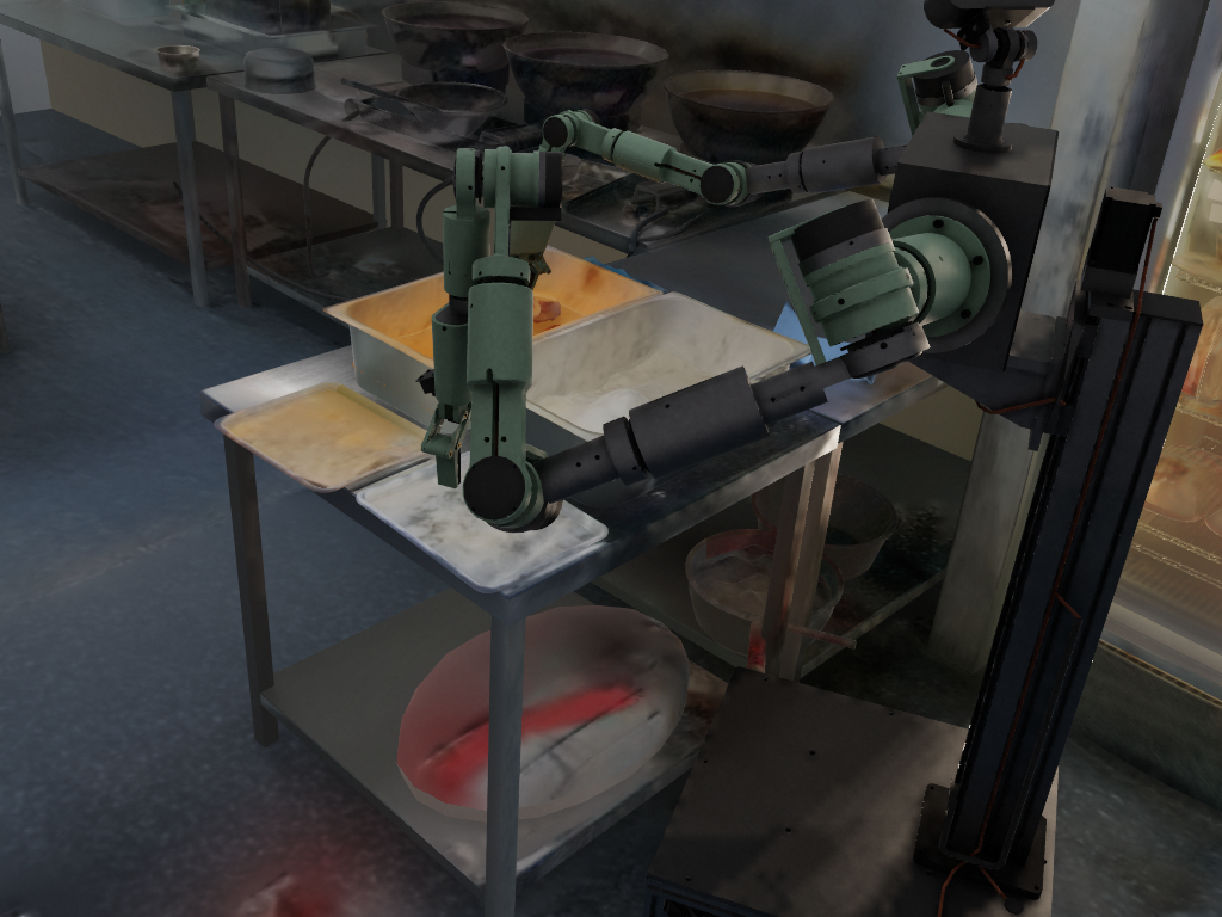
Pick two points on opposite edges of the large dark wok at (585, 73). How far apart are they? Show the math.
Real size ≈ 41.0 cm
Opposite edges: (510, 67), (657, 80)
Size in pixels = sqrt((657 - 510)^2 + (80 - 67)^2) = 148 px
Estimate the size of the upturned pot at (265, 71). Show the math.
Real size ≈ 21.3 cm
Opposite edges: (244, 71), (313, 71)
Size in pixels = 313 - 244 = 69 px
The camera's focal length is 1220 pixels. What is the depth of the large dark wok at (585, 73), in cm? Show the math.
Distance = focal length * real size / size in pixels = 1220 * 41.0 / 148 = 338.0 cm
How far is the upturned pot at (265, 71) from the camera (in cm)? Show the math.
Distance = focal length * real size / size in pixels = 1220 * 21.3 / 69 = 376.6 cm
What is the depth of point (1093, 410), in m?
1.476
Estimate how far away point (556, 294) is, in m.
2.438
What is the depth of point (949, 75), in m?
1.760
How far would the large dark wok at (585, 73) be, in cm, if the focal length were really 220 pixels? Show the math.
Distance = focal length * real size / size in pixels = 220 * 41.0 / 148 = 60.9 cm
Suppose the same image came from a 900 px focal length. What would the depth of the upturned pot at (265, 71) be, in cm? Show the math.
Distance = focal length * real size / size in pixels = 900 * 21.3 / 69 = 277.8 cm
